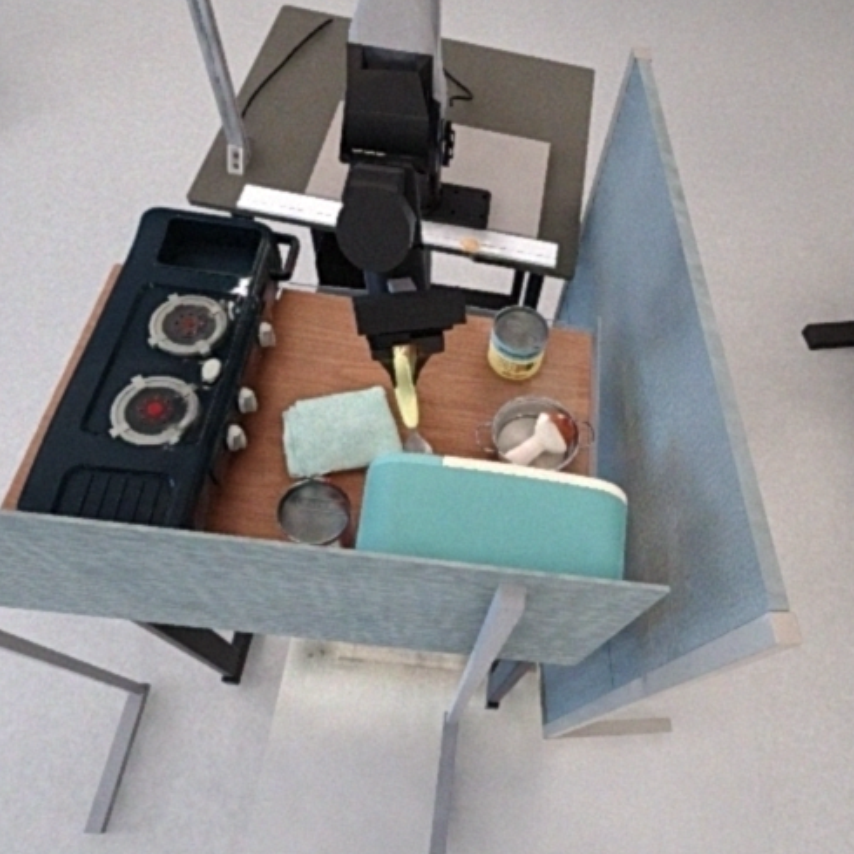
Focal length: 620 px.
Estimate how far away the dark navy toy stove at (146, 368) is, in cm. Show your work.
Actual size ≈ 17.9 cm
Endpoints: (85, 343), (247, 411)
Size in the image = √((247 - 85)² + (411 - 343)²) = 176 px
Depth = focal length × actual size / size in the image = 620 × 17.9 / 176 = 63.1 cm
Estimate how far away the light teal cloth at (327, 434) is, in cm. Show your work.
Actual size ≈ 12.0 cm
Endpoints: (284, 443), (393, 421)
Size in the image = √((393 - 284)² + (443 - 421)²) = 111 px
Depth = focal length × actual size / size in the image = 620 × 12.0 / 111 = 67.0 cm
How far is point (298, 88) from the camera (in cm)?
93.6
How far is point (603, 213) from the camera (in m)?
0.855
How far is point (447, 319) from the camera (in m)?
0.510
